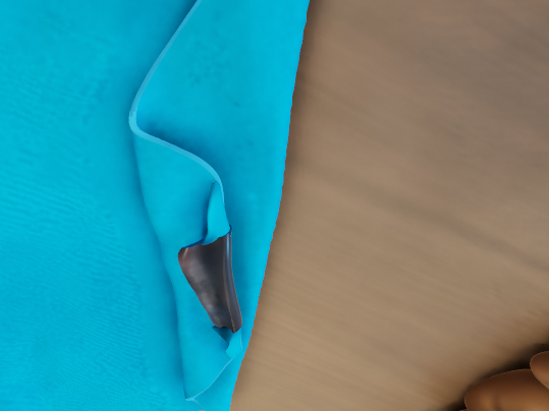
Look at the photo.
The camera's distance to the spot at pixel <525, 295> comes out to 7.7 in.
The spot at pixel <73, 19> lies at a distance from the spot at pixel <525, 295> of about 6.9 in.
Seen from the camera, the spot at pixel <315, 332> lies at a depth of 8.1 in.
The scene depth at the spot at pixel <132, 377> is 8.3 in.
When the spot at pixel <119, 204> and the spot at pixel <73, 19> are compared by distance to the camera, the closer is the spot at pixel <73, 19>.
The spot at pixel <329, 165> is at a depth of 6.1 in.
The range from the camera to the spot at pixel <438, 182> is 6.4 in.
